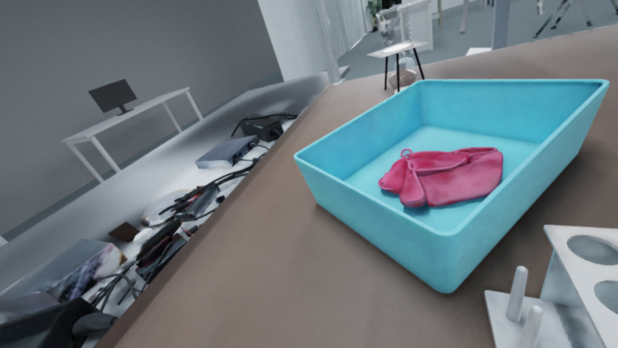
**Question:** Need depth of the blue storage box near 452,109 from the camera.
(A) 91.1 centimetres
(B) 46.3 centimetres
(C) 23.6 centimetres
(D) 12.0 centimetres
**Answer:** (B)

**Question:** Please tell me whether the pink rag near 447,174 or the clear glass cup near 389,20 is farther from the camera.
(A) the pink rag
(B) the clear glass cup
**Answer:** (B)

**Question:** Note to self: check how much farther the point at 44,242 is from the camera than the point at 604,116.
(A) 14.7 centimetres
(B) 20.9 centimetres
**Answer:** (B)

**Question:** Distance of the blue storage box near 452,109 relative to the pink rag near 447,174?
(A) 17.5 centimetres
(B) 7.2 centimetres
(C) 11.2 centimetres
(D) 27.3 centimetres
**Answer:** (A)

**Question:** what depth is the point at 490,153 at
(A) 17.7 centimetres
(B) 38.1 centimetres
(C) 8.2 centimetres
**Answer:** (B)

